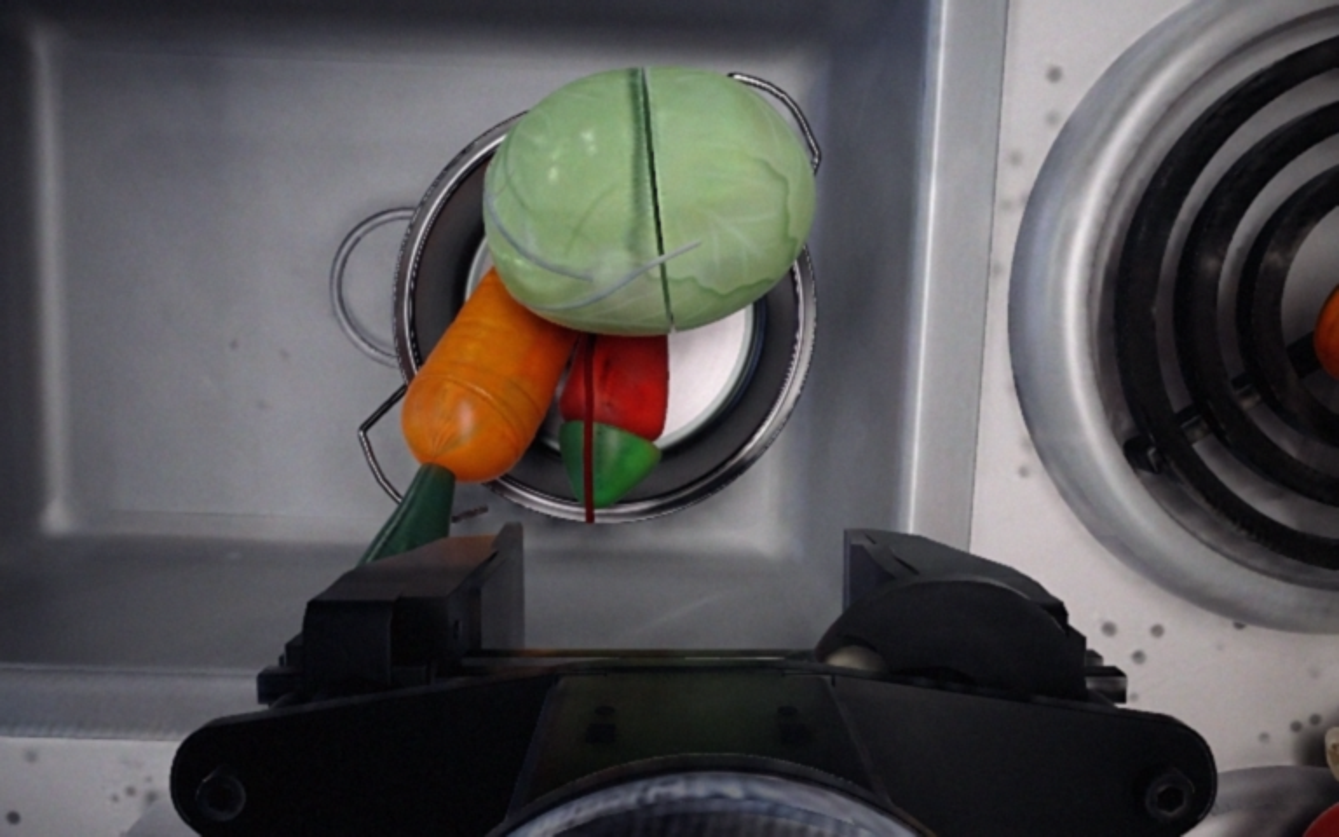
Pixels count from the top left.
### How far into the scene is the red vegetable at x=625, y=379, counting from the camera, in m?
0.239 m.

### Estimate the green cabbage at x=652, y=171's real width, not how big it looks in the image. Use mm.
68 mm.

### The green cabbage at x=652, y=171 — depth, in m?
0.211 m.

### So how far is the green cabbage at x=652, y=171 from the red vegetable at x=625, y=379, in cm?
5.0 cm.

